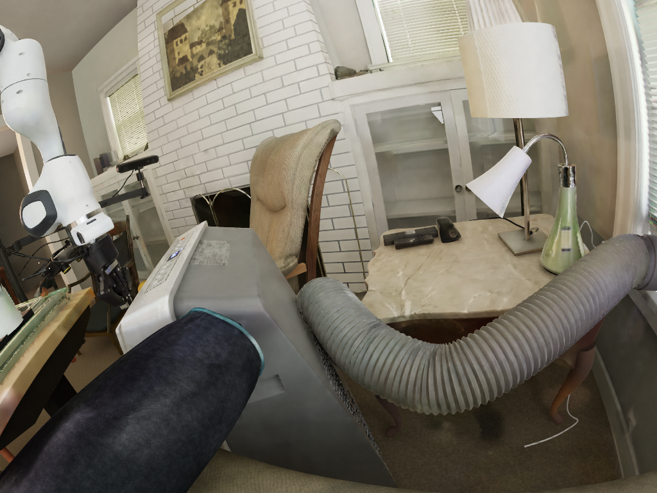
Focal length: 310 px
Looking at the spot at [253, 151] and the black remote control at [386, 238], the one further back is the spot at [253, 151].
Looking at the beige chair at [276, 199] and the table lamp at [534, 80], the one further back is the beige chair.
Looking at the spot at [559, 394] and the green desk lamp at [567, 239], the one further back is the spot at [559, 394].
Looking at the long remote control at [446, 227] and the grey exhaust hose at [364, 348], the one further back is the long remote control.
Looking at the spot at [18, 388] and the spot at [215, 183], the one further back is the spot at [215, 183].
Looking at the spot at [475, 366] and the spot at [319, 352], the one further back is the spot at [319, 352].
